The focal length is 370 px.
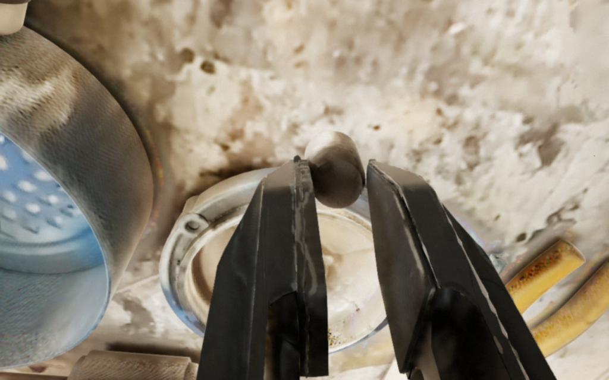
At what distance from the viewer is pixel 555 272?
17.4cm

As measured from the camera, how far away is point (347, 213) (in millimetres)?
147

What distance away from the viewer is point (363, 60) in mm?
132

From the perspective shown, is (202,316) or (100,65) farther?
(202,316)

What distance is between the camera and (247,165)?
0.155 m

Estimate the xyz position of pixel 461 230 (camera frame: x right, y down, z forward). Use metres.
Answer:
(0.031, 0.008, 0.072)

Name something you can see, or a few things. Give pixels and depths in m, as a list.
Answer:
- short dark cylinder [342,158]: 0.095 m

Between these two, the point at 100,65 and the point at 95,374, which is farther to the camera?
the point at 95,374

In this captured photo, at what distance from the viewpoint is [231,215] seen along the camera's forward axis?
0.145 m

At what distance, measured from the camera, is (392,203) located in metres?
0.074

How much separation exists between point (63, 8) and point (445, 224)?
0.136 meters

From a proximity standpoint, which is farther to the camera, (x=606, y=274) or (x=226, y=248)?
(x=606, y=274)

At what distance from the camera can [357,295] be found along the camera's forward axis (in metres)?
0.191

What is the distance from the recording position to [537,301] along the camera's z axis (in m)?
0.204

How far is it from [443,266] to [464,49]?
103 millimetres

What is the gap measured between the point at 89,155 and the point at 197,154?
4.7 cm

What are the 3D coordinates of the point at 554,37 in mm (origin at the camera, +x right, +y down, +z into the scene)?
(88, -54, 129)

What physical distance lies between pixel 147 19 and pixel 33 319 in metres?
0.131
